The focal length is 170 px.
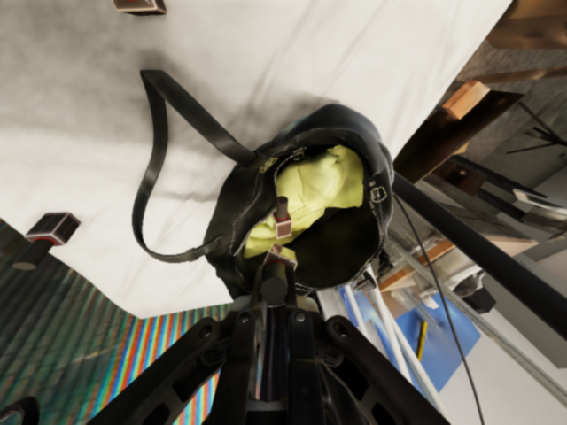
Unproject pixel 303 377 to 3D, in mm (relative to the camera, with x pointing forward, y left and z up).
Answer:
(62, -7, -62)

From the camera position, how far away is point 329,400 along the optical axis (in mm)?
716

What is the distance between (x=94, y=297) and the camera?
82.2 centimetres

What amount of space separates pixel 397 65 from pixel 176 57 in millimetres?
274

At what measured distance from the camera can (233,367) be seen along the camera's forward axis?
6.5 cm

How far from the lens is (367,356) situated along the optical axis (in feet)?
0.235

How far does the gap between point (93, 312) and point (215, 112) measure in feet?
3.814

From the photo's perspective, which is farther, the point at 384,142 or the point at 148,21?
the point at 384,142

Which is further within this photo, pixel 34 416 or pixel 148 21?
pixel 148 21

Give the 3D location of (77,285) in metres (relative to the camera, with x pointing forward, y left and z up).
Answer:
(0.832, 1.034, -0.367)

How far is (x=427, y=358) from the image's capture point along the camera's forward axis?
122.5 cm

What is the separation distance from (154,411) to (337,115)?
0.826 ft

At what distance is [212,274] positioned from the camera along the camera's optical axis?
0.489m

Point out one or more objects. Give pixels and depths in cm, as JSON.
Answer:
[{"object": "wooden furniture", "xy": [521, 76], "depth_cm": 97.7}, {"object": "black strap", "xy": [246, 199], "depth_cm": 21.2}, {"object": "nail polish bottle", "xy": [60, 235], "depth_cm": 22.9}]

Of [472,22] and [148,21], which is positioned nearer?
[148,21]

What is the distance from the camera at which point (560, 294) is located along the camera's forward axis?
154 mm

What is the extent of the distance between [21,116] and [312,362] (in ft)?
1.075

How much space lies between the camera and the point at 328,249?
0.300 meters
